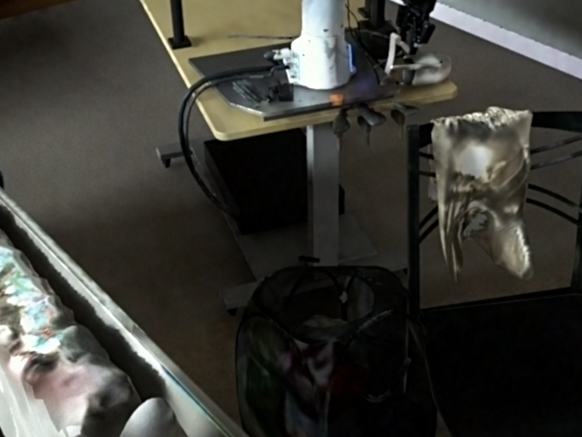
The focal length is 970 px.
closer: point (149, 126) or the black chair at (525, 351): black chair at (525, 351)
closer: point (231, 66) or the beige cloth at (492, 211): beige cloth at (492, 211)
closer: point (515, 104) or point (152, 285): point (152, 285)
